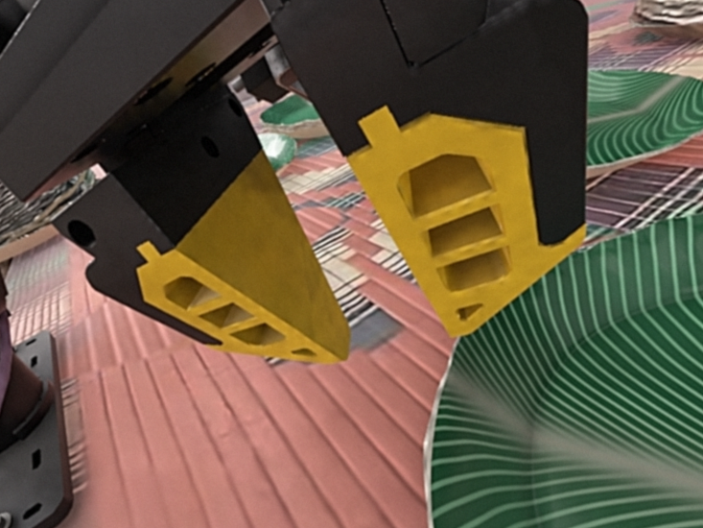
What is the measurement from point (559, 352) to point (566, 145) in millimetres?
171

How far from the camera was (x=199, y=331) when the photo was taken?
0.268 ft

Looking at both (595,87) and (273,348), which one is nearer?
(273,348)

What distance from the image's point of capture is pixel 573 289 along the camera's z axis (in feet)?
0.71

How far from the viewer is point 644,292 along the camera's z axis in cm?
22.4

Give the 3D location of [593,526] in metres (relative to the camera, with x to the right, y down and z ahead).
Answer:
(0.073, 0.089, 0.144)

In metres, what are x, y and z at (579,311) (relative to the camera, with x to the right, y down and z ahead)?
(0.101, 0.025, 0.213)

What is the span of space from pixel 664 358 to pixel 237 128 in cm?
20.4

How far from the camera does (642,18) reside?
2.355ft

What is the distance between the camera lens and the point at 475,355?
17.8 cm

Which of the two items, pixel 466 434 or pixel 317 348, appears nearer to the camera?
pixel 317 348

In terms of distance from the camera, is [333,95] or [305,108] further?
[305,108]

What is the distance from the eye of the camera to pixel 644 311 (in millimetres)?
220

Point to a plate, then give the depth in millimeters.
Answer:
(627, 108), 506 millimeters

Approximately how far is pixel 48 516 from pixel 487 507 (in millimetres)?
209

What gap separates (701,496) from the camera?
15.2 centimetres

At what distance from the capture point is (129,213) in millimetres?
54
